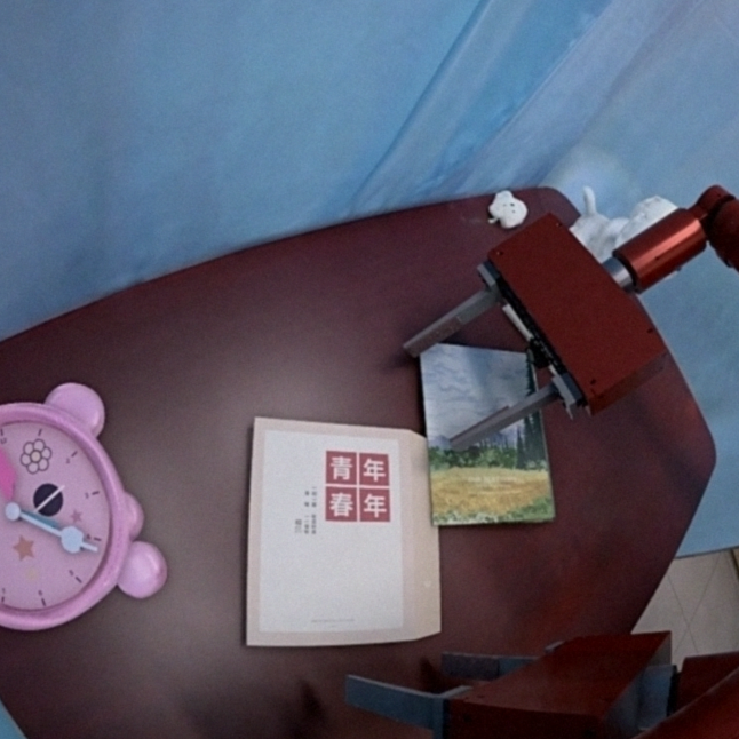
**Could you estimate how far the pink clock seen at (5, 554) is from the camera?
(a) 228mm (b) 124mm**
(a)

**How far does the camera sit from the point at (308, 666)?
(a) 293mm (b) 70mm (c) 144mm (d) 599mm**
(a)

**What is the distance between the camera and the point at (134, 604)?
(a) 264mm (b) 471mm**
(a)

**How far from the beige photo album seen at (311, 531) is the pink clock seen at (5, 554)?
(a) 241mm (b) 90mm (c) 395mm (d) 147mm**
(a)

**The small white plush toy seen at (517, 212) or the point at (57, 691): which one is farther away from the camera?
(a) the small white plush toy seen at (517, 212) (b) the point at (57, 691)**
(a)

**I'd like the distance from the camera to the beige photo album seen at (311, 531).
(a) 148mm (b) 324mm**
(b)

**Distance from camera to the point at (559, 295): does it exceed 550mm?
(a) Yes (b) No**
(b)

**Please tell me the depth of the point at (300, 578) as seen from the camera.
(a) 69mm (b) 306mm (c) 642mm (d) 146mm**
(b)

